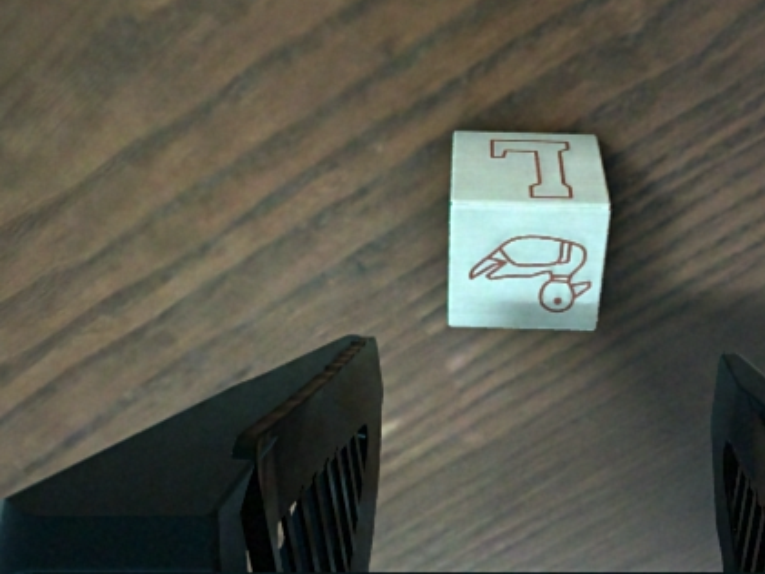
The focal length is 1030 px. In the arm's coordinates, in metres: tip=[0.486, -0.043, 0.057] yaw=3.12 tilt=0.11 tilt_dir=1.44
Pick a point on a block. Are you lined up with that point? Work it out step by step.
Block: at (511, 222)
Where the gripper would land: (525, 242)
Error right in the image ≈ -0.003 m
Error up in the image ≈ 0.004 m
Image right, in the arm's axes = (cos(yaw), sin(yaw)) = (cos(3.12), sin(3.12)) = (-1.000, 0.022)
Image up, in the arm's axes = (-sin(yaw), cos(yaw)) = (-0.022, -1.000)
Move = error right × image right + error up × image up = -0.003 × (-1.000, 0.022) + 0.004 × (-0.022, -1.000) = (0.003, -0.004) m
Target = tip + move = (0.486, -0.043) + (0.003, -0.004) = (0.489, -0.047) m
Distance to move = √(0.003² + (-0.004)²) = 0.005 m
Lined up (within 0.02 m)? 0.005 < 0.02, so yes
